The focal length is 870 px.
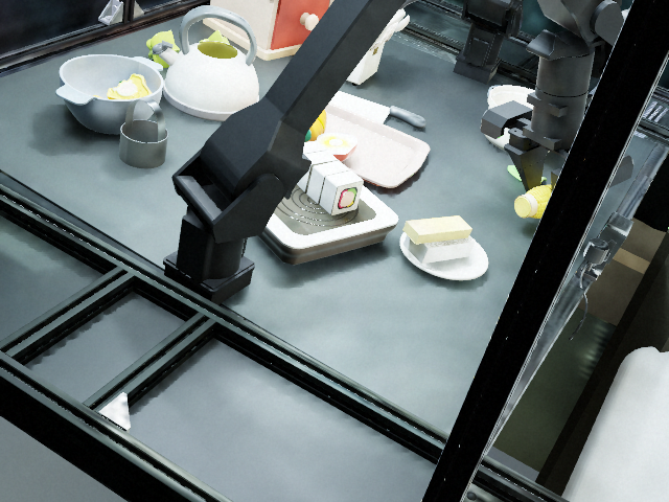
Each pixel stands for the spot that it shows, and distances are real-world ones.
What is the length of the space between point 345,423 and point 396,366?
0.093 metres

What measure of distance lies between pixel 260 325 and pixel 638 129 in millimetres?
836

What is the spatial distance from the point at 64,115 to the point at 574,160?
0.807 meters

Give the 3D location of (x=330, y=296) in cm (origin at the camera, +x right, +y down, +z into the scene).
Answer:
(-0.4, 4.5, 86.9)

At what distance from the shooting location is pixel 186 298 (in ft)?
2.622

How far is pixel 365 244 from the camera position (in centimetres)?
93.9

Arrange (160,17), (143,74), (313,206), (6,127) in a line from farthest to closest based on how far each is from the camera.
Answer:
(160,17) → (143,74) → (6,127) → (313,206)

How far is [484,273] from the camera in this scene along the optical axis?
962 millimetres

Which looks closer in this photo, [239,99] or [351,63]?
[351,63]

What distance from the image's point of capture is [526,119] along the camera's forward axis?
1.038 meters

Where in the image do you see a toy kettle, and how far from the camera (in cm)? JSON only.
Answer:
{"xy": [197, 92], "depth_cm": 108.9}

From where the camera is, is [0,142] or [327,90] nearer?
[327,90]

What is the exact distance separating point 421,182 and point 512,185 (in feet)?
0.435

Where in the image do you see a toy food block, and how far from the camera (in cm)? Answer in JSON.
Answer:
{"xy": [446, 250], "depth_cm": 93.9}

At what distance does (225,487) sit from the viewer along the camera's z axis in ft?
2.149

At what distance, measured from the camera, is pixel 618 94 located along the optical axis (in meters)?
0.355

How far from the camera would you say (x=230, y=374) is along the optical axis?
2.468ft

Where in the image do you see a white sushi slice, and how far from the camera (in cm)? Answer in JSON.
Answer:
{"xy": [324, 170], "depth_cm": 92.1}

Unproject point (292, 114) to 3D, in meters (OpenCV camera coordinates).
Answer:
(-0.036, -0.118, 0.749)

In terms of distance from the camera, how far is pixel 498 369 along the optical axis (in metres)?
0.442
